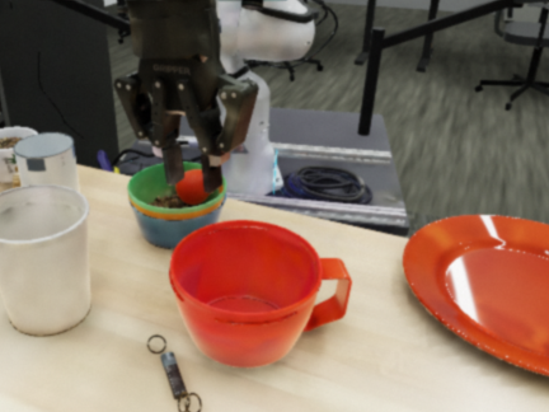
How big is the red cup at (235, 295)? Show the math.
Real size ~ 13.9 cm
Edge pixels: (184, 321), (317, 255)
Size in the image = sqrt((317 - 184)**2 + (321 - 255)**2) = 148 px
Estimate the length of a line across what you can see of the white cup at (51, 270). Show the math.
Real size ~ 14.7 cm
Edge pixels: (21, 187), (73, 327)
Size in the image = sqrt((73 - 21)**2 + (327 - 187)**2) = 149 px
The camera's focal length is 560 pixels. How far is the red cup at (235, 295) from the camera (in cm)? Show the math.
Depth = focal length * real size / size in the image = 560 * 13.9 / 148 = 52.6 cm
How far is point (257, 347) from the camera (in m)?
0.47
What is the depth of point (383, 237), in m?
0.69
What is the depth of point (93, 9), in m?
1.39
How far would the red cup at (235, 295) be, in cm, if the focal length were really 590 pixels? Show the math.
Depth = focal length * real size / size in the image = 590 * 13.9 / 148 = 55.4 cm
